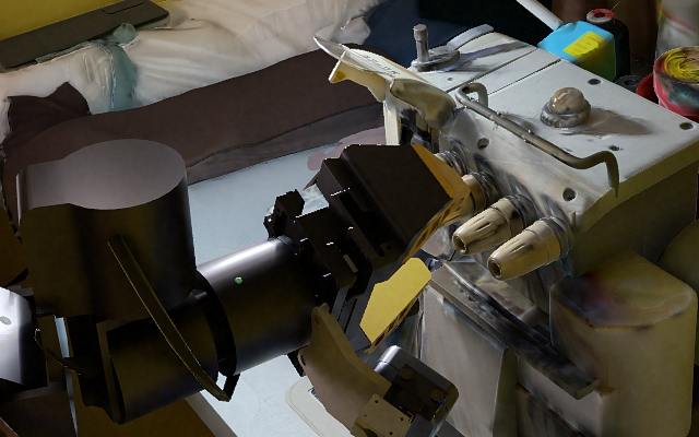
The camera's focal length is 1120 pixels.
- Camera-to-spot at pixel (320, 307) range, in centimetres? Roughly is fine. Digits only.
= 53
- Which is nearer to us in this shot, the sewing machine tension knob seen at (485, 235) or the spot at pixel (581, 35)?
= sewing machine tension knob seen at (485, 235)
- Given 50 cm, is the spot at pixel (464, 14) nearer the camera than that? Reply YES or NO.
= NO
